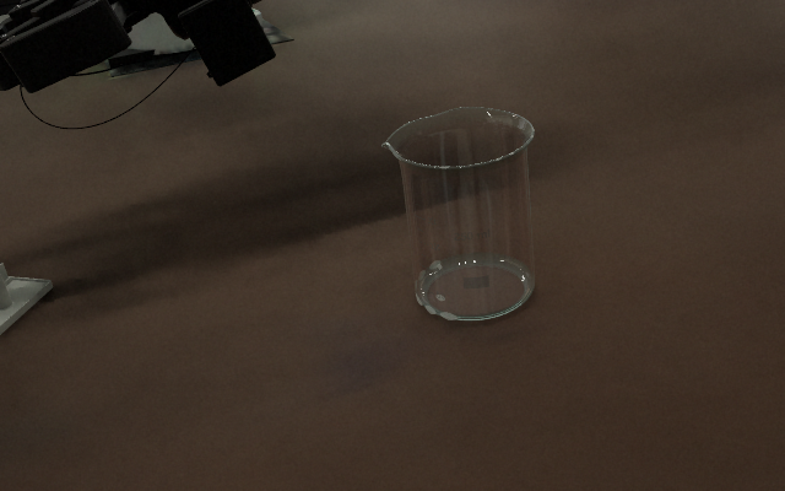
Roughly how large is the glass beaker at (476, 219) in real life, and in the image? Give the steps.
Actual size: about 11.8 cm
Endpoints: (451, 109), (499, 316)
Size in the image = sqrt((499 - 451)^2 + (316 - 109)^2) = 212 px
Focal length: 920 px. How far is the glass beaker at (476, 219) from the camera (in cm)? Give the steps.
Distance = focal length * actual size / size in the image = 920 * 11.8 / 212 = 51.2 cm
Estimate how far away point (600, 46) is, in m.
0.886
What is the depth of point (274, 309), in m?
0.538
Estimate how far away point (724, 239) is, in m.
0.546
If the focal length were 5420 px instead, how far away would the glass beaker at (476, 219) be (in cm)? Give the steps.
Distance = focal length * actual size / size in the image = 5420 * 11.8 / 212 = 301.7 cm
